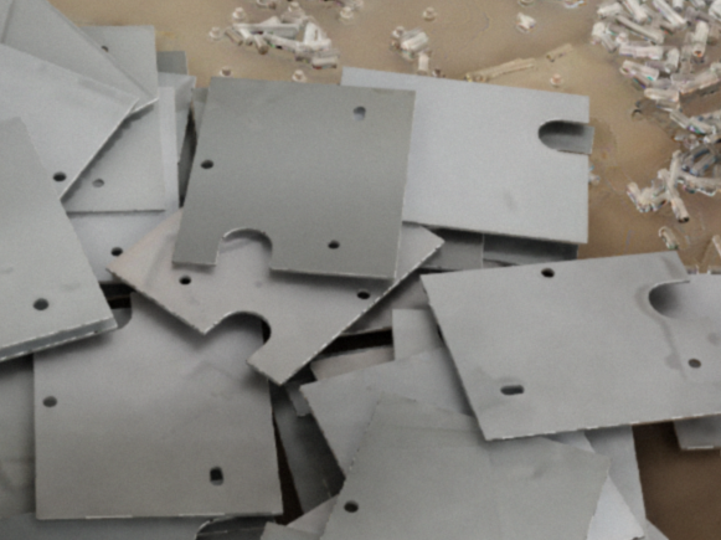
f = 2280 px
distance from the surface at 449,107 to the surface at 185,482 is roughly fifteen centimetres
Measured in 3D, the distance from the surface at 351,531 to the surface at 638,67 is twenty centimetres.
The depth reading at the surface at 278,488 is fifty-five centimetres.
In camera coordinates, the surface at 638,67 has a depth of sixty-seven centimetres.
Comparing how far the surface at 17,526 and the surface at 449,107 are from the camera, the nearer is the surface at 17,526.
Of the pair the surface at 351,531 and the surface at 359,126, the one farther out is the surface at 359,126.
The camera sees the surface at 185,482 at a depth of fifty-five centimetres.
